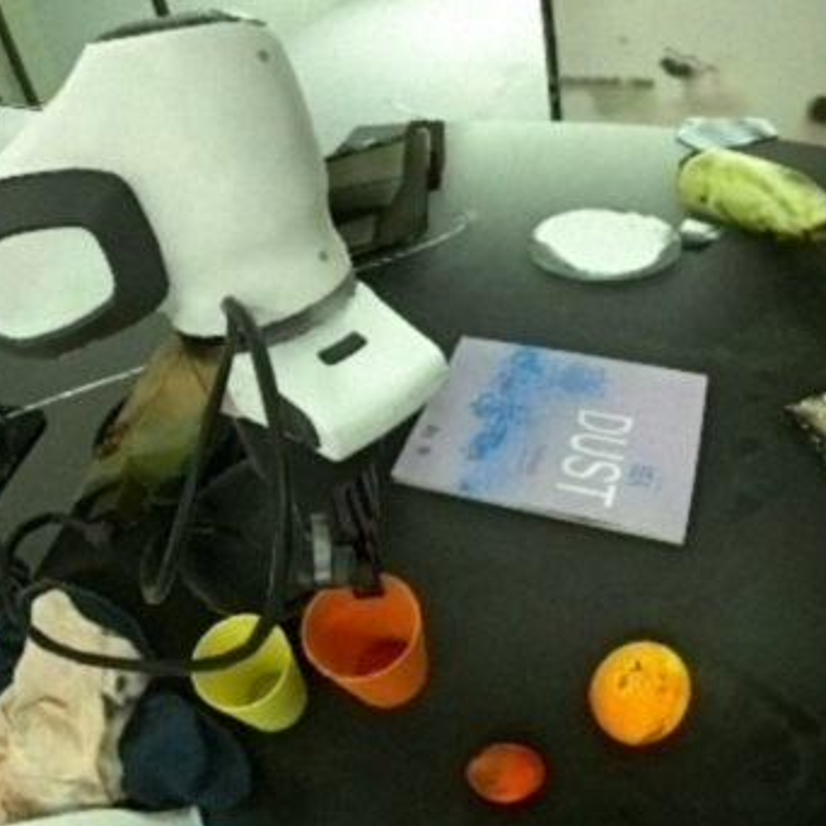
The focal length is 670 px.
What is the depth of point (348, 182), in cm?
79.5
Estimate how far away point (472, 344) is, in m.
0.753
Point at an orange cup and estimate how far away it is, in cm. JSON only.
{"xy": [334, 629], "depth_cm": 44.8}
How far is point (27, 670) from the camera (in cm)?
46.4
